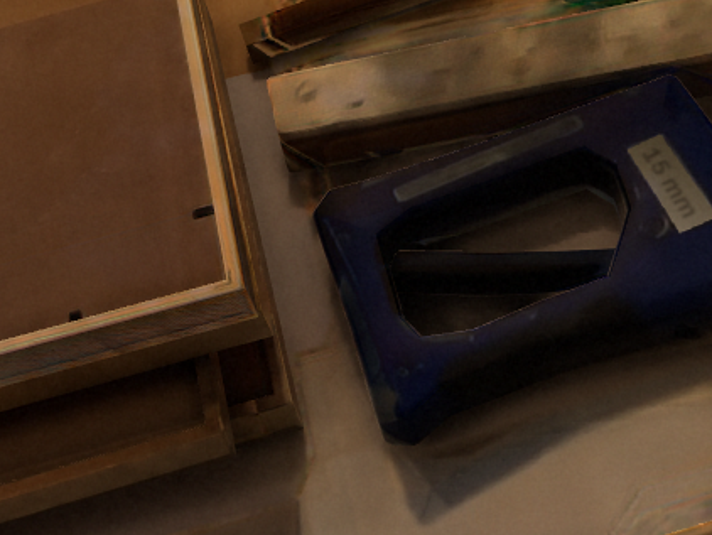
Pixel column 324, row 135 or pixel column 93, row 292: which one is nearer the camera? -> Pixel column 93, row 292.
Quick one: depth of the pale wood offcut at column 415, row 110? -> ~64 cm.
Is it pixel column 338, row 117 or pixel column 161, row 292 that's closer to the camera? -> Pixel column 161, row 292.
